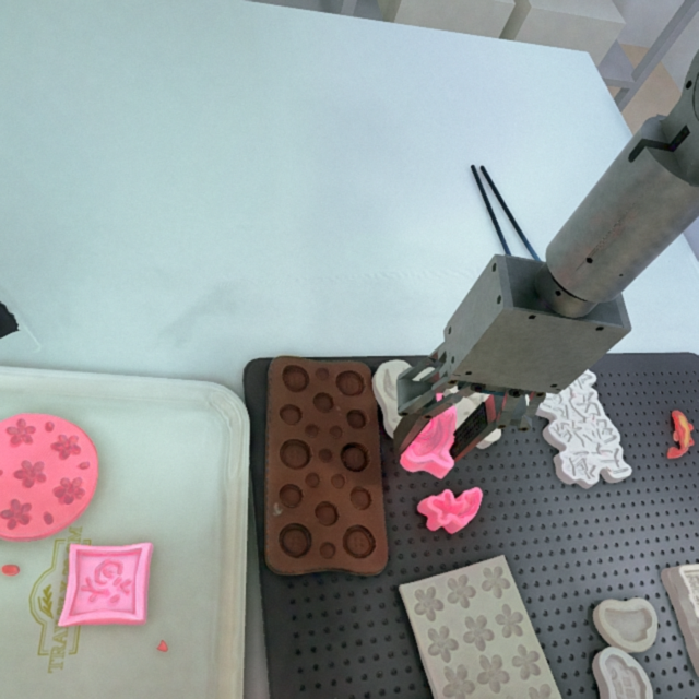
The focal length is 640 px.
The depth of pixel (40, 265) exceeds that of the pink square mould @ (101, 593) by 5.8 inches.
The real-world distance between the plain beige bean-shaped mould @ (634, 629) and the pink square mould @ (101, 593) is approximately 18.7 inches.
The range from the camera to the brown round button mould @ (342, 447) is 24.2 inches.
Relative to the camera, pixel (94, 615) sits at a depth of 18.8 inches.
In camera coordinates, the grey flower sheet mould @ (459, 632) has a depth of 21.6 inches.
For the white text mould @ (578, 422) versus pixel (487, 34), the deeper object is pixel (487, 34).
